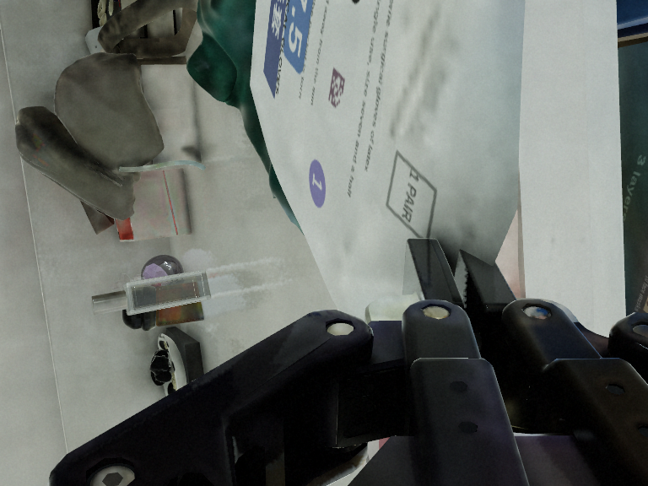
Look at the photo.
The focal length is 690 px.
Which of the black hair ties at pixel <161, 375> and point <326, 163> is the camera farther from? The black hair ties at pixel <161, 375>.
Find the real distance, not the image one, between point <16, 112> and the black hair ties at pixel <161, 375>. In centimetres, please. 33.5cm.
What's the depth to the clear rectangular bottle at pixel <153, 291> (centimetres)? 69.7cm.
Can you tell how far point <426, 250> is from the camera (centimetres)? 16.0cm.
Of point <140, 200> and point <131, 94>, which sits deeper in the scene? Point <140, 200>.
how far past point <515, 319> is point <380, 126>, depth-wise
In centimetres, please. 5.3cm.
